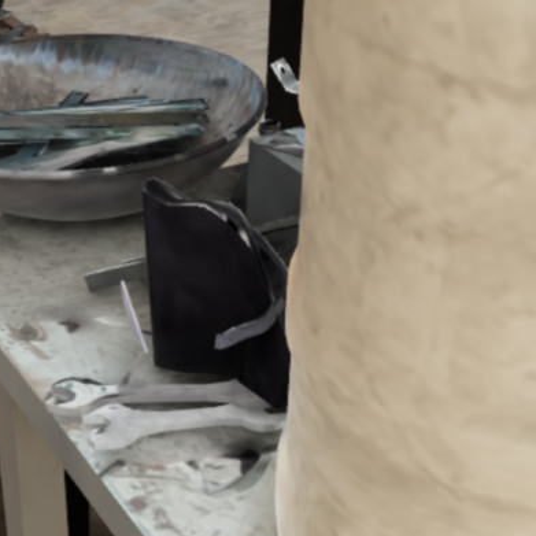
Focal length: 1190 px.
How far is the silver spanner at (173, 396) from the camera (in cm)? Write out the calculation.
Real size: about 12.7 cm
Edges: (71, 396), (258, 396)
Apparent size = 258 - 71 = 187 px
Distance from the camera = focal length * real size / apparent size = 1190 * 12.7 / 187 = 80.8 cm
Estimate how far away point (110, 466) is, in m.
0.759
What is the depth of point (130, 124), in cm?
107.9
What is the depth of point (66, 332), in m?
0.889
